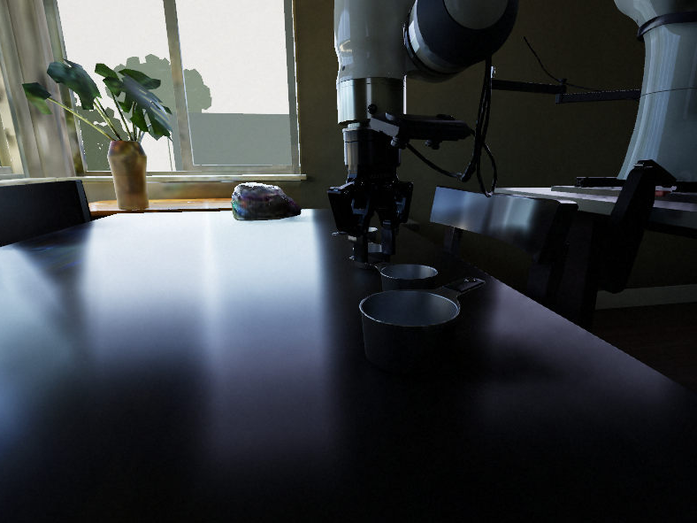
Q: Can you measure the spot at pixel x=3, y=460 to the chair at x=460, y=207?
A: 76.9 cm.
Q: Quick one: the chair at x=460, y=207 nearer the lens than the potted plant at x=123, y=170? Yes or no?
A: Yes.
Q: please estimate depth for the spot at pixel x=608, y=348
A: 34.8 cm.
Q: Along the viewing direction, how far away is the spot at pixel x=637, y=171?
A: 52.0 cm.
